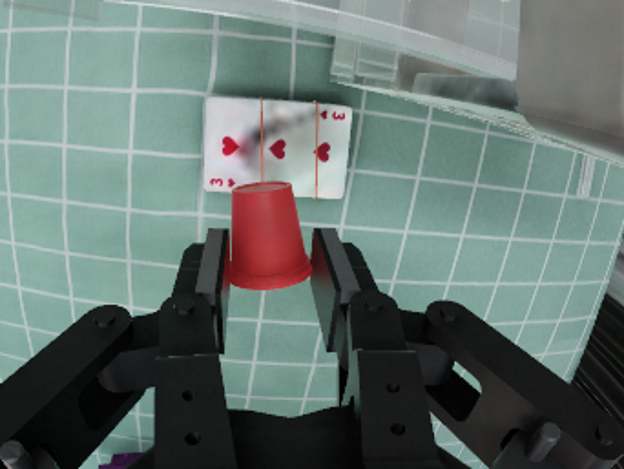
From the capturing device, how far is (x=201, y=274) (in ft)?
0.345

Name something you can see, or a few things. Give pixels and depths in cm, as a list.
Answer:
- small red cup (265, 230): 12.6 cm

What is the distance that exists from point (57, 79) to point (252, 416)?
0.238m

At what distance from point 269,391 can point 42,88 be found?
0.918ft

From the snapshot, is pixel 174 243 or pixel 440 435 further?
pixel 440 435

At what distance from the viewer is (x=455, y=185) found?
0.889 ft

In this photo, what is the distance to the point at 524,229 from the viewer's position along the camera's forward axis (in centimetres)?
29.4

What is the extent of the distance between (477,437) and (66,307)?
285 millimetres

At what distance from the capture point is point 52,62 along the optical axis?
0.201 meters

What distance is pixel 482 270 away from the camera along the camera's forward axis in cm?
30.2

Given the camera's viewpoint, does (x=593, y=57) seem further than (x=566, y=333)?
No

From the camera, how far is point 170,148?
23.4 cm

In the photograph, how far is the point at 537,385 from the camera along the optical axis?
0.075 m

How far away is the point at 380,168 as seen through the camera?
0.850 feet

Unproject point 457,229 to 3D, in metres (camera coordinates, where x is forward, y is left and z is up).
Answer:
(0.284, -0.104, 0.002)

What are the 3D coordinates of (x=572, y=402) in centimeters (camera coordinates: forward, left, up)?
(7.0, -5.5, -3.6)

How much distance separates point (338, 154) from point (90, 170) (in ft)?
0.511
